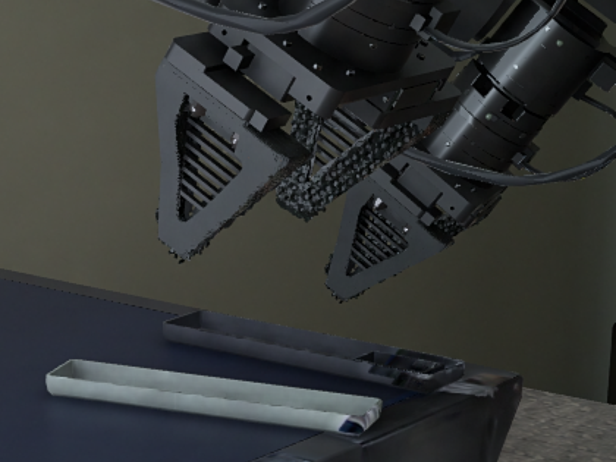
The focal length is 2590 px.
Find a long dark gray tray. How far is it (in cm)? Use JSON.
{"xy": [412, 373], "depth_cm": 158.8}
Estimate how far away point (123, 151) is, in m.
2.304
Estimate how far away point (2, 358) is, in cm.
165.0
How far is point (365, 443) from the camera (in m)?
1.491
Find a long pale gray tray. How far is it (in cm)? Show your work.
Position in the image: (332, 415)
Edge pixels: (46, 375), (376, 418)
Apparent size = √((376 - 46)² + (418 - 375)²) = 333 px
Physical size ≈ 20.3 cm
Distance from the camera = focal length × physical size / apparent size = 2590 × 20.3 / 333 = 157.9 cm
